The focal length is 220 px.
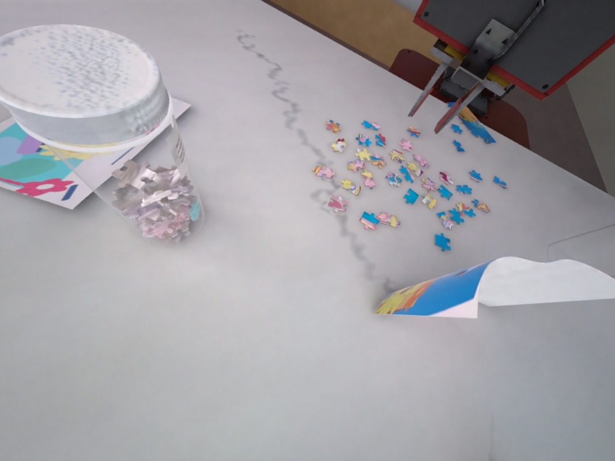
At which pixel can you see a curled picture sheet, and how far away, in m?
(516, 287), 0.188 m

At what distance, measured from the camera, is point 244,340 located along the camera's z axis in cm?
16.7

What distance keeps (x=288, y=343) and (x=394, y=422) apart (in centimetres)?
10.0

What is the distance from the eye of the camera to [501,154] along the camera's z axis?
1.230 feet

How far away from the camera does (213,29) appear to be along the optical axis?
1.059 feet

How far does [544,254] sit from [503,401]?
0.209 meters

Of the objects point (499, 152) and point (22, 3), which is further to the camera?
point (499, 152)

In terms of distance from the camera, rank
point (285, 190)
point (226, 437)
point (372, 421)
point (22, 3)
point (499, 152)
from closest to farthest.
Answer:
point (226, 437)
point (372, 421)
point (285, 190)
point (22, 3)
point (499, 152)

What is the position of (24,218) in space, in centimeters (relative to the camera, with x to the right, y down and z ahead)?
(-21.0, -0.9, 16.6)

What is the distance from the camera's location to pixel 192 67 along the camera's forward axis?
278 mm

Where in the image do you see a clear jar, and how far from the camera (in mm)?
(140, 190), 116 mm

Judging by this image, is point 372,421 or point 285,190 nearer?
point 372,421

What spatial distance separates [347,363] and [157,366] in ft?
0.447

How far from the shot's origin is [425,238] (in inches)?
9.99

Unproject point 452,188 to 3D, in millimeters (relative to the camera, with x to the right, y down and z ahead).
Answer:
(198, -57, 304)

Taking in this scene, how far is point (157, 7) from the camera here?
1.025 feet

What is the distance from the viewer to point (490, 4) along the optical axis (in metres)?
0.202

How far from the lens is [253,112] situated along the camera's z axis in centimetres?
27.1

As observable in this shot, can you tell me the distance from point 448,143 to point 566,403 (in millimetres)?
333
